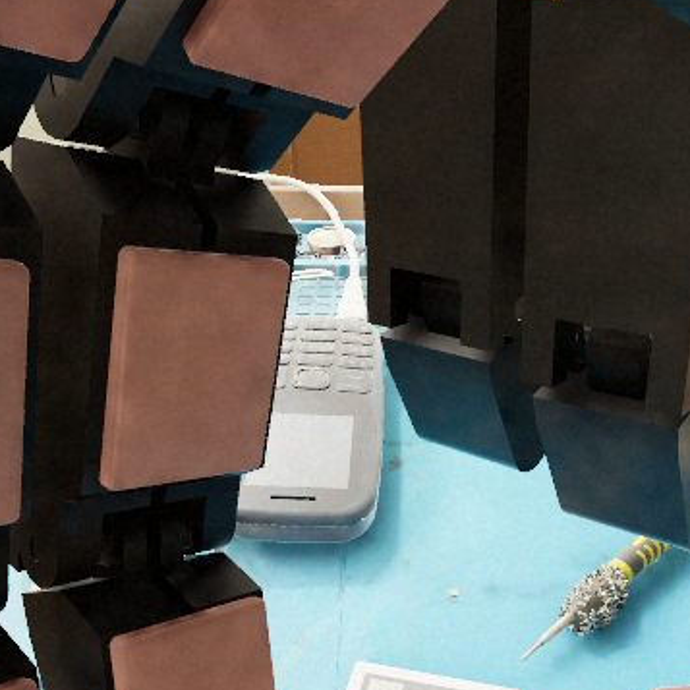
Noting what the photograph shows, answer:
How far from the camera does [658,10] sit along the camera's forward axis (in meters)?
0.114

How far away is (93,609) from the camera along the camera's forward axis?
0.361 ft

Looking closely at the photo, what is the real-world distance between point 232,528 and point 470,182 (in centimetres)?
6.7

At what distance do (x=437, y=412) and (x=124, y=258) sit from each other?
87mm

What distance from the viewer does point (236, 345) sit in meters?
0.112

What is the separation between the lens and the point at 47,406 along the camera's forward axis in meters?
0.109

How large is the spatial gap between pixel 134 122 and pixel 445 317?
71 millimetres

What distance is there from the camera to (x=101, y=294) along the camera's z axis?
0.100 metres

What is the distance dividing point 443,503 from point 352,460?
0.032 m

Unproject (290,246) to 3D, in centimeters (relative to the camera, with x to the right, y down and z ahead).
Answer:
(-0.7, -1.2, 11.8)

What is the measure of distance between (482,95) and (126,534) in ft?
0.276

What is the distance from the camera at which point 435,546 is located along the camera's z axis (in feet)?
0.796

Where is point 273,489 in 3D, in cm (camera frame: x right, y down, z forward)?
(-2.0, 4.2, 24.3)

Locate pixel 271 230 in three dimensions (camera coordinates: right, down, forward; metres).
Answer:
(-0.009, -0.014, 0.115)

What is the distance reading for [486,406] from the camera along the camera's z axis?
159 millimetres

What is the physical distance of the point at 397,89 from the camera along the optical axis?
14.9 cm

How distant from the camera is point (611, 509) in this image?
14.9 centimetres
